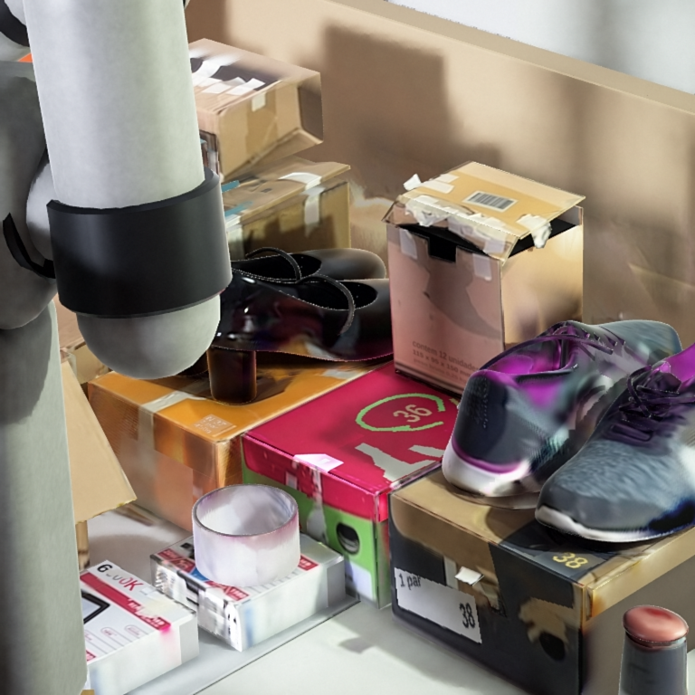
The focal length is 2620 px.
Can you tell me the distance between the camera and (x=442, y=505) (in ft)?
6.245

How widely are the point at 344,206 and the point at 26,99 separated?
892 millimetres

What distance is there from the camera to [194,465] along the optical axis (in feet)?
6.776

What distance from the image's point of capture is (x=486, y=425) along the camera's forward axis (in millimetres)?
1900

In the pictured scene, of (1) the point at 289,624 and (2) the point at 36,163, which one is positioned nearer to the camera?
(2) the point at 36,163

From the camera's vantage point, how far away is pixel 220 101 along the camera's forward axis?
7.476ft

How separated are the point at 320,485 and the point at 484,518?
0.156m

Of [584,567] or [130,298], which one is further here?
[584,567]

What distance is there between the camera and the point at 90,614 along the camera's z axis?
1923 mm

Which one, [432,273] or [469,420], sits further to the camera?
[432,273]

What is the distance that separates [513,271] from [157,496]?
35.4cm

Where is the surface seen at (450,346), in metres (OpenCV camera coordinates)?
(0.081, -0.001, 2.056)

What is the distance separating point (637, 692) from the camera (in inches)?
68.96

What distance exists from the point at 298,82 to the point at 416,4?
0.248 metres

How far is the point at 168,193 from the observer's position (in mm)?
1385

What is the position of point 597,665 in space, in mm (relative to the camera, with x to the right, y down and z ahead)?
(176, 224, 1843)

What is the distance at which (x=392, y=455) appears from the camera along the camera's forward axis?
78.58 inches
